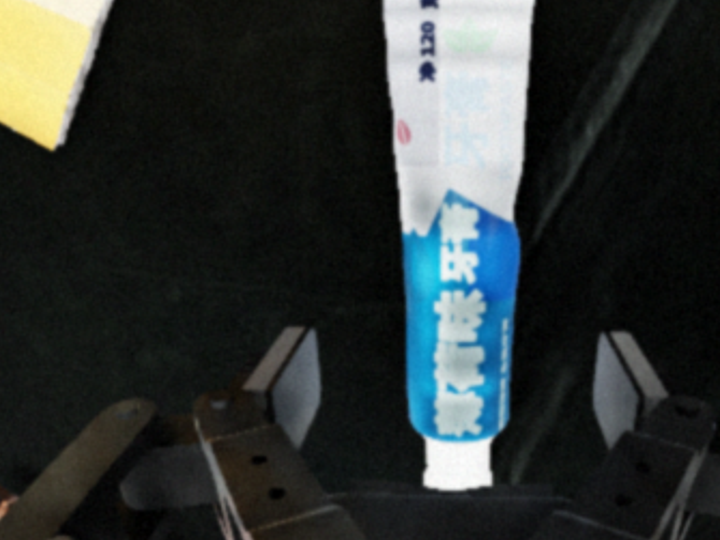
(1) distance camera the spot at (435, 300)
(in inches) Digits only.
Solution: 7.4
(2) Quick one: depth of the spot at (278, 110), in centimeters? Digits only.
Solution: 20.4
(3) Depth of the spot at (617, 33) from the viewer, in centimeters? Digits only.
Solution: 17.4
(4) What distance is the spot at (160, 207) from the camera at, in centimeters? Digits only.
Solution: 22.6
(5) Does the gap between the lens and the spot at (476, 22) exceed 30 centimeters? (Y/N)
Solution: N
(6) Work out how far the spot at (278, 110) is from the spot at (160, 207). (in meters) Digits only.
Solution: 0.060
